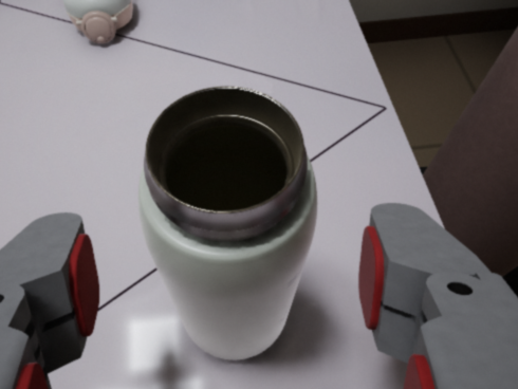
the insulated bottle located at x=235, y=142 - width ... 5.7 cm
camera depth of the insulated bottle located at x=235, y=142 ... 16.7 cm
